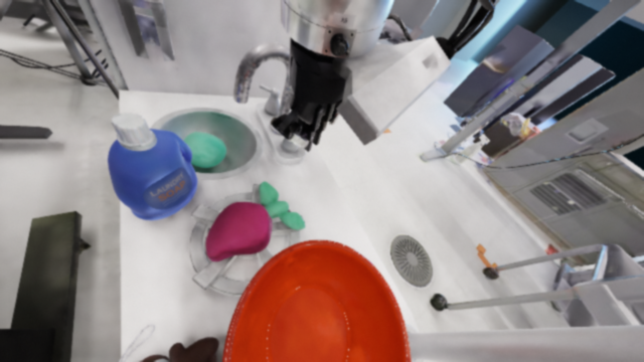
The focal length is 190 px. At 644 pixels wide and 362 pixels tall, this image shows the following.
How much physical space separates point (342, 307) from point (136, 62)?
0.457 meters

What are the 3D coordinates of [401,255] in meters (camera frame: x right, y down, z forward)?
(0.359, 0.336, 0.856)

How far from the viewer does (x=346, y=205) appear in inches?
13.57

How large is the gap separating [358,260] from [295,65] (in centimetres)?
21.0

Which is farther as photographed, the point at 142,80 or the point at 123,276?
the point at 142,80

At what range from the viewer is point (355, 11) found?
0.125 metres

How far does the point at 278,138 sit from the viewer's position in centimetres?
35.4

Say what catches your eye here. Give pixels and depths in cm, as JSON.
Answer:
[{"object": "green round toy", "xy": [208, 156], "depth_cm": 32.0}, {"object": "blue detergent bottle", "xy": [159, 188], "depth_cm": 19.0}, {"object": "pink beet toy", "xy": [240, 222], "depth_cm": 20.3}, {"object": "tap knob", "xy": [272, 102], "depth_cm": 36.5}]

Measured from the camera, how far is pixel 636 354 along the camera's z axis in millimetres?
102

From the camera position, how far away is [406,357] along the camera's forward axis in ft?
0.553

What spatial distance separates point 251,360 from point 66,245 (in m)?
0.600

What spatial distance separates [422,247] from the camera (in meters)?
0.926

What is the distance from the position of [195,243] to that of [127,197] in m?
0.078

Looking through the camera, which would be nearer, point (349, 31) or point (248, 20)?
point (349, 31)

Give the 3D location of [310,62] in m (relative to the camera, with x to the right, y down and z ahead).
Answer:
(-0.010, -0.103, 0.167)

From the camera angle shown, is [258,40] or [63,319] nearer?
[258,40]

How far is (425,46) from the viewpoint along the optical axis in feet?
0.581

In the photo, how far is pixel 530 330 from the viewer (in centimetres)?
14.6
